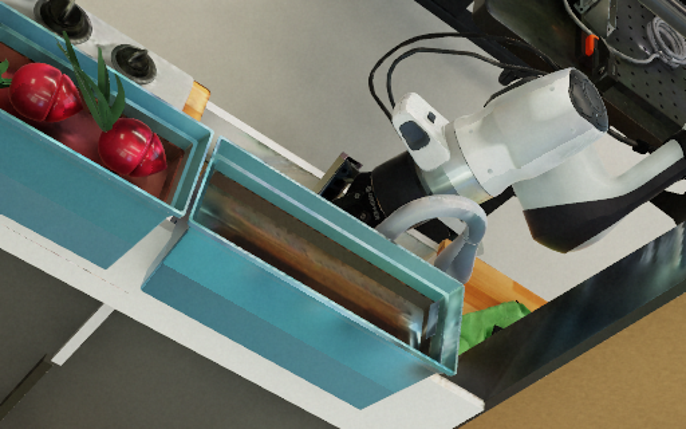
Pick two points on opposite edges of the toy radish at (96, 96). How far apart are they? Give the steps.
Real size ≈ 11.5 cm
Endpoints: (66, 50), (147, 175)
Apparent size = √((147 - 66)² + (175 - 50)²) = 149 px
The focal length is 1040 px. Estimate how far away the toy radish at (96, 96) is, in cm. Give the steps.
Depth = focal length · real size / apparent size = 1040 · 11.5 / 149 = 80.3 cm
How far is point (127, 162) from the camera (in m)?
0.796
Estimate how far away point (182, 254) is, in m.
0.821
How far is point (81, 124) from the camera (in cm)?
82.6
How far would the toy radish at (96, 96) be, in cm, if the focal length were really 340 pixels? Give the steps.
Depth = focal length · real size / apparent size = 340 · 11.5 / 149 = 26.2 cm
